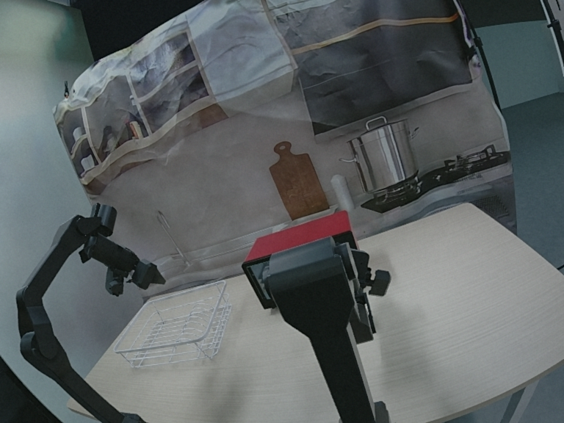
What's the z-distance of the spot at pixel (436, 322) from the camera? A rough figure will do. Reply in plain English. The spot at pixel (436, 322) appears at a camera distance of 52 centimetres.
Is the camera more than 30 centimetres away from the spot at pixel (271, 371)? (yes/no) Yes.
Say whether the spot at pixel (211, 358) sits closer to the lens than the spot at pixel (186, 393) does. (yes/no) No.
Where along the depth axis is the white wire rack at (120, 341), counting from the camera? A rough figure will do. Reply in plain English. The distance from the camera to the white wire rack at (120, 341) comes out to 77 centimetres.
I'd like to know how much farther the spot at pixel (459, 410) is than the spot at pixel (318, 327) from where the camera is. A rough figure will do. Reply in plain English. The difference in camera distance, the spot at pixel (459, 410) minus the spot at pixel (318, 327), is 7 centimetres.
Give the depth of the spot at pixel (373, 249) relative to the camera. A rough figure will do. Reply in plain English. The range from the camera to the spot at pixel (373, 249) is 93 centimetres.
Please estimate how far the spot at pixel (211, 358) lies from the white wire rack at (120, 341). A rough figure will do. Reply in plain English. The estimated distance from the white wire rack at (120, 341) to the spot at pixel (211, 358) is 36 centimetres.
